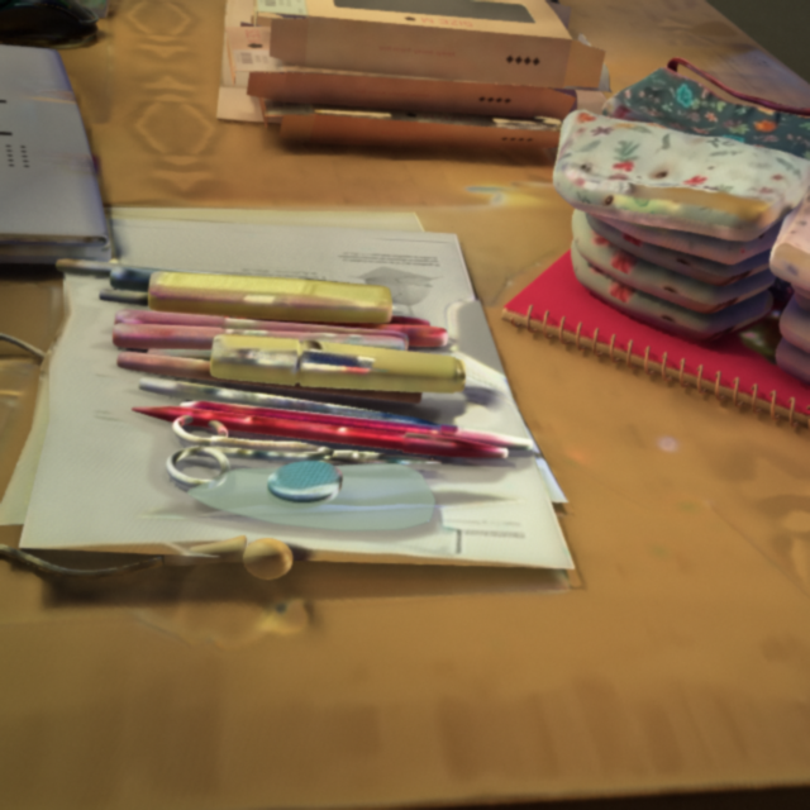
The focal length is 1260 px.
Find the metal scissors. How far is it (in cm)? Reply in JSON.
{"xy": [296, 451], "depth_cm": 53.8}
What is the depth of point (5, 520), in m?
0.471
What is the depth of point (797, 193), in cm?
62.9
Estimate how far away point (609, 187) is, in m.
0.639
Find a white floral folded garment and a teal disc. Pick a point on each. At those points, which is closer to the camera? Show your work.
White floral folded garment: pixel (692, 195), depth ≈ 61.7 cm
Teal disc: pixel (290, 484), depth ≈ 50.9 cm
Comparison: 50.9 < 61.7
Closer to the camera: teal disc
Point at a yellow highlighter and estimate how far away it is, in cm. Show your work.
Pixel: (370, 373)
Edge pixels: (211, 355), (465, 376)
Apparent size = √((465 - 211)² + (376 - 355)²) = 255 px
Actual size ≈ 11.6 cm
Distance from the camera = focal length · actual size / apparent size = 1260 · 11.6 / 255 = 57.3 cm
